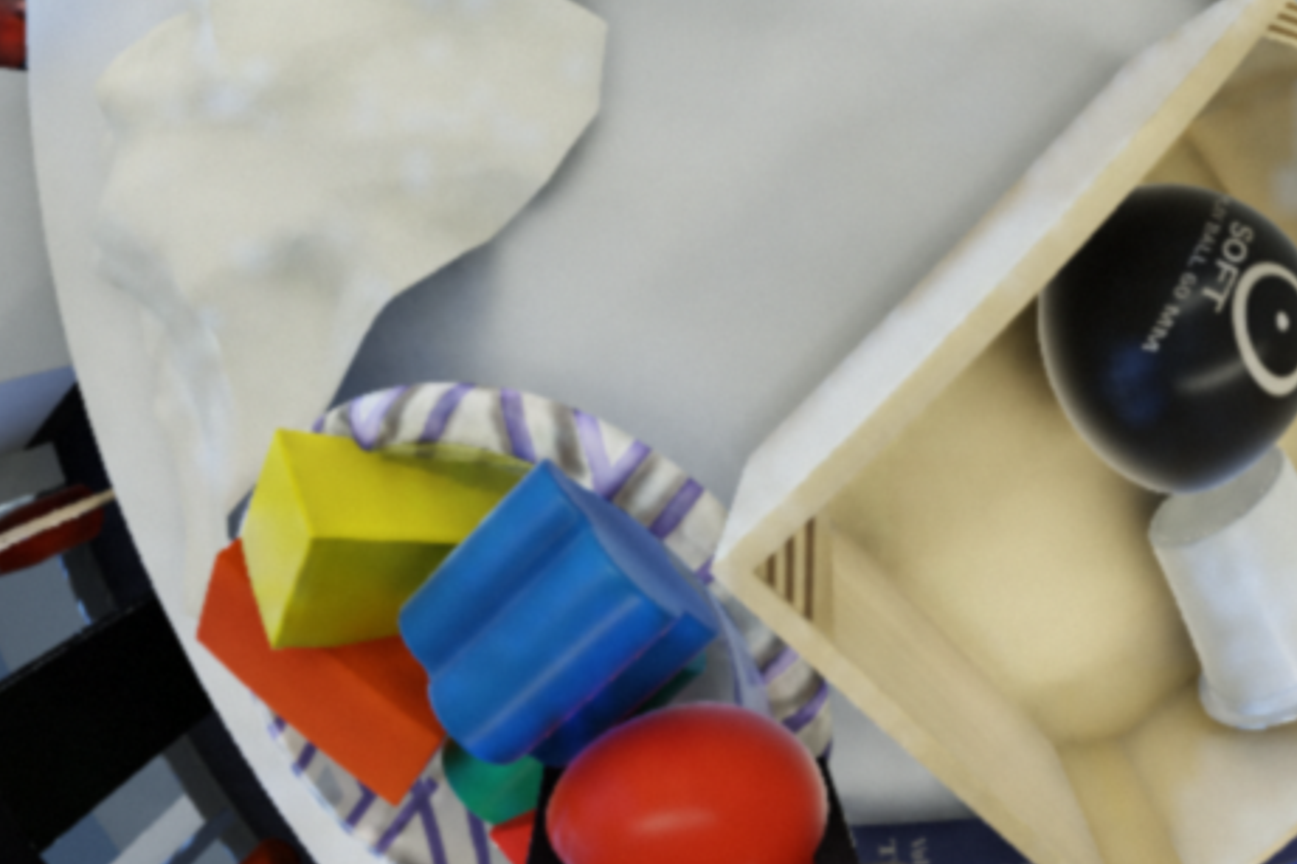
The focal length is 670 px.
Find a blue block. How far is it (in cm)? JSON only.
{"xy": [580, 631], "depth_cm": 9.5}
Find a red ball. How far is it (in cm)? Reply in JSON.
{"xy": [696, 811], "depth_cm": 9.1}
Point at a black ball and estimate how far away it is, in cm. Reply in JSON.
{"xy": [1143, 322], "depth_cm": 7.6}
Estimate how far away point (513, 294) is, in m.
0.15
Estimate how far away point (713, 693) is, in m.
0.16
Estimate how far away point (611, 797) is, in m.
0.10
